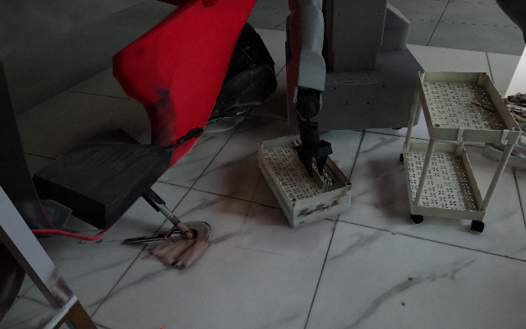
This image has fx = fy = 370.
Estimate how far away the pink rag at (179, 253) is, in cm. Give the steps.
True size ≈ 14.5 cm
Opposite edges: (153, 255), (202, 252)
Apparent size = √((202 - 153)² + (255 - 252)²) = 49 px
Distance = focal length × true size / apparent size = 370 × 14.5 / 49 = 109.5 cm
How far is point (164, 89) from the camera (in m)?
1.094
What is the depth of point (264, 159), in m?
1.227
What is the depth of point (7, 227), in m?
0.522
